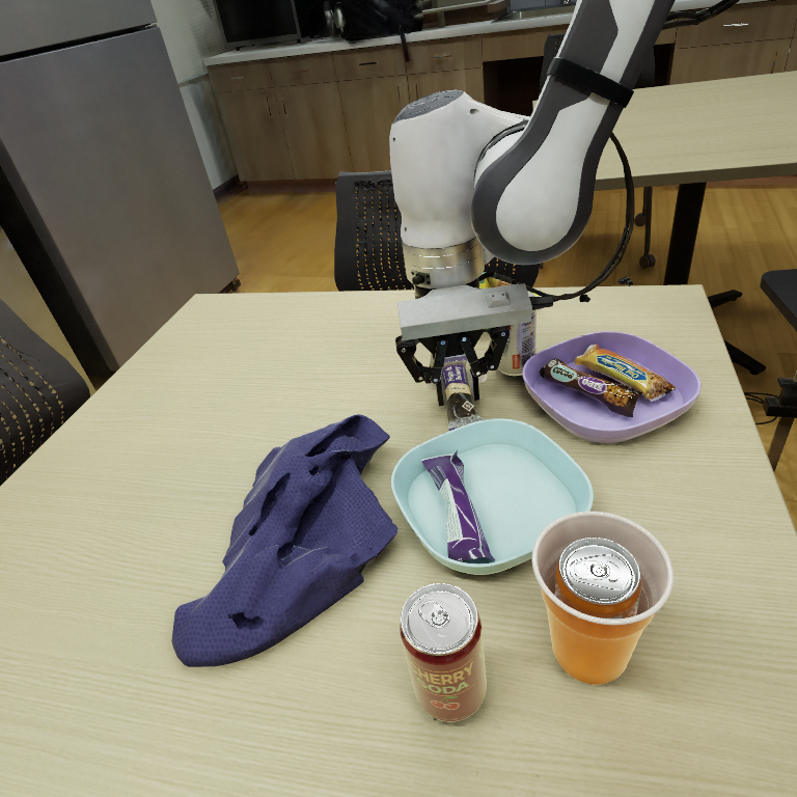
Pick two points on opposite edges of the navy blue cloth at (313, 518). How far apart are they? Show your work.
Physical size ≈ 29.2 cm
Opposite edges: (213, 666), (378, 425)
Size in pixels = √((378 - 213)² + (666 - 425)²) = 292 px
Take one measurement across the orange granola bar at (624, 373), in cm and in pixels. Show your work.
Physical size ≈ 11.9 cm
Opposite edges: (584, 353), (667, 394)
Size in pixels = √((667 - 584)² + (394 - 353)²) = 93 px
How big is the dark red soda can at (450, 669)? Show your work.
Physical size ≈ 10.7 cm
Opposite edges: (429, 584), (463, 718)
Size in pixels = √((463 - 429)² + (718 - 584)²) = 138 px
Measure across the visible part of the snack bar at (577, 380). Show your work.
Physical size ≈ 12.5 cm
Opposite edges: (544, 366), (636, 405)
Size in pixels = √((636 - 544)² + (405 - 366)²) = 100 px
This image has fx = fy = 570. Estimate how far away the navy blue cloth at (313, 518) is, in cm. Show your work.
Distance from the camera = focal length × physical size / size in pixels = 570 × 29.2 / 292 = 57.0 cm
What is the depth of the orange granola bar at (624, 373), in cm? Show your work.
Distance from the camera = focal length × physical size / size in pixels = 570 × 11.9 / 93 = 72.9 cm
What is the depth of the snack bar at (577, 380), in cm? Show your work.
Distance from the camera = focal length × physical size / size in pixels = 570 × 12.5 / 100 = 71.2 cm
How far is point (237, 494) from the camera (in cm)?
66.9
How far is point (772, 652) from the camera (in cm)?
44.8
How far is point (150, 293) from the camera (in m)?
2.237
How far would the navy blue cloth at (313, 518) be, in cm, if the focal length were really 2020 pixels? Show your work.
Distance from the camera = focal length × physical size / size in pixels = 2020 × 29.2 / 292 = 202.0 cm
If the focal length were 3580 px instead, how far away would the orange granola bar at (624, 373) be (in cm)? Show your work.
Distance from the camera = focal length × physical size / size in pixels = 3580 × 11.9 / 93 = 458.1 cm
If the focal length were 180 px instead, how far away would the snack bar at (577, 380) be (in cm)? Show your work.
Distance from the camera = focal length × physical size / size in pixels = 180 × 12.5 / 100 = 22.5 cm
